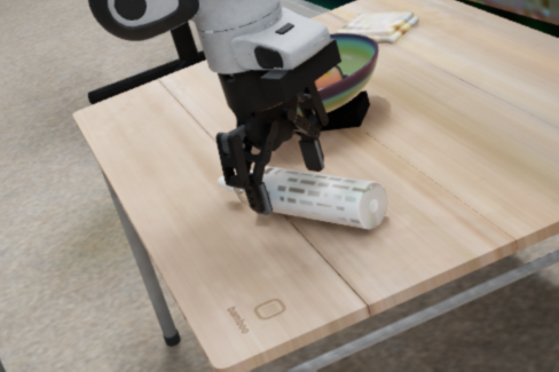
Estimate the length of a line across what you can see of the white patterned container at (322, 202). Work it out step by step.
Real span ≈ 4.8 cm
Edge pixels: (320, 220), (327, 175)
Span in the image = sqrt((327 - 320)^2 + (220 - 175)^2) = 46 px
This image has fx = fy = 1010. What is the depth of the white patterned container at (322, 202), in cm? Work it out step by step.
Depth = focal length * real span / span in the image = 1010 * 4.8 / 46 = 105.4 cm
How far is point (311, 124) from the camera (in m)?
1.094
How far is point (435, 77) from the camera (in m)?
1.319
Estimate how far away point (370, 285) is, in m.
0.946
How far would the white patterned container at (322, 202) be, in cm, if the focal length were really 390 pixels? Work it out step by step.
Depth = focal length * real span / span in the image = 390 * 4.8 / 46 = 40.7 cm
